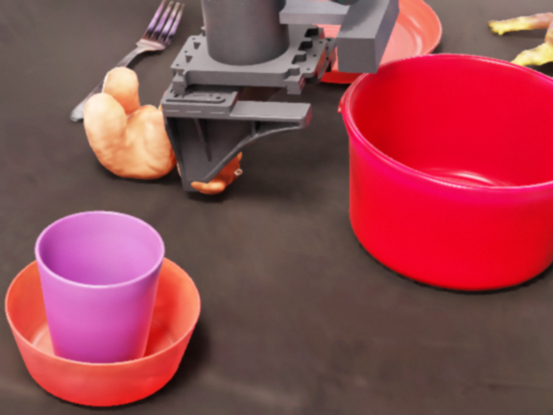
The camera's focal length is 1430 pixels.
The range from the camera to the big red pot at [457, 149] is 108 cm.
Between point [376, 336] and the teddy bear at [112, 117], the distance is 25 cm.
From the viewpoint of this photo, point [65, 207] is 102 cm away.
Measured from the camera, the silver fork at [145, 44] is 122 cm away.
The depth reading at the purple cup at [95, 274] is 89 cm.
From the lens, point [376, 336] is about 93 cm away.
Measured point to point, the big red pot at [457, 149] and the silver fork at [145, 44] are 30 cm apart.
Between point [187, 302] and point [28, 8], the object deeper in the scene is point [28, 8].
